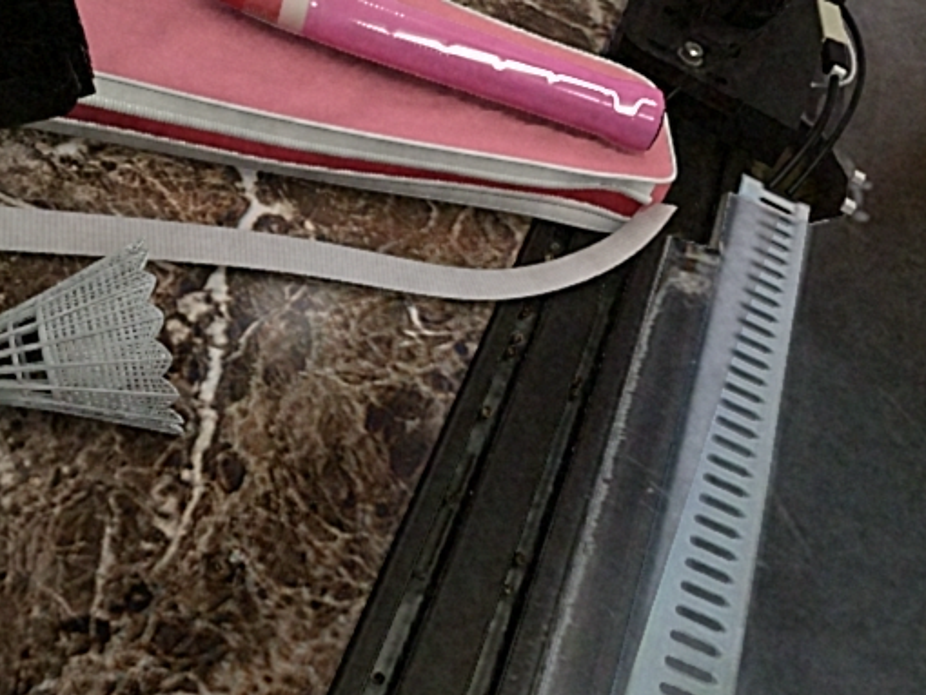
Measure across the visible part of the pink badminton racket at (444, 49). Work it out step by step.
Real size: about 2.5 cm
Endpoints: (434, 81), (454, 22)
Apparent size = sqrt((454 - 434)^2 + (81 - 22)^2) = 62 px
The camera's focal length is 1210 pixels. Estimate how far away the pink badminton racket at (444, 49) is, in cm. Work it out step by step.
Depth = focal length * real size / apparent size = 1210 * 2.5 / 62 = 48.8 cm
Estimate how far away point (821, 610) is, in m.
0.453
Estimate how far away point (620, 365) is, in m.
0.498
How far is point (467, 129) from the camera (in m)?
0.502
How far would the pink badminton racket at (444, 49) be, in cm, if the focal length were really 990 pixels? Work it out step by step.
Depth = focal length * real size / apparent size = 990 * 2.5 / 62 = 39.9 cm
